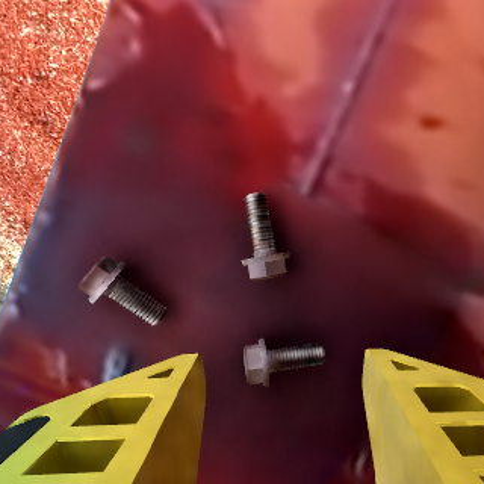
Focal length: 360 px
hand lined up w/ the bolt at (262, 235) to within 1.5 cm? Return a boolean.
false

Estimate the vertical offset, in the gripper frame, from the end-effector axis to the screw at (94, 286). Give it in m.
up by 0.021 m

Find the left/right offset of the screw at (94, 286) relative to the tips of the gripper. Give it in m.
left by 0.046 m

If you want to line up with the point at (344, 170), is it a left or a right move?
right

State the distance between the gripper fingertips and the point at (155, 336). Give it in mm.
38 mm

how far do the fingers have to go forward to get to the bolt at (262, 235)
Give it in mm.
12 mm

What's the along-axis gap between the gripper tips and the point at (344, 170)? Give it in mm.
23 mm

